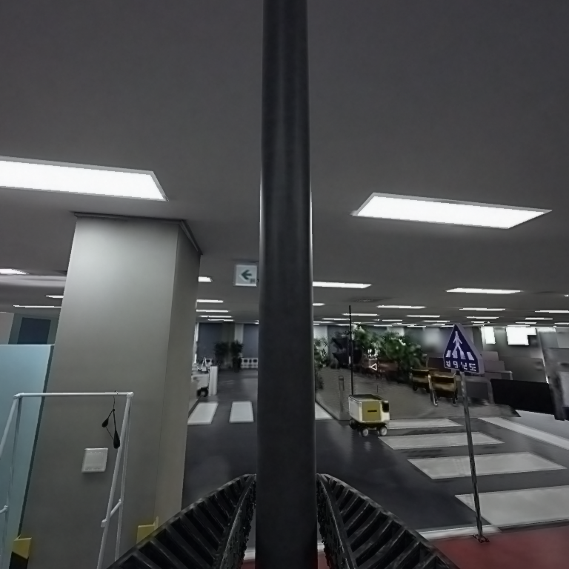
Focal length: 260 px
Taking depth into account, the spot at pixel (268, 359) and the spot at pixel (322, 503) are 0.05 m apart.
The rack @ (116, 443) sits 1.24 m from the camera.
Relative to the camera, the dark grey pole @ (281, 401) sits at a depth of 0.07 m.
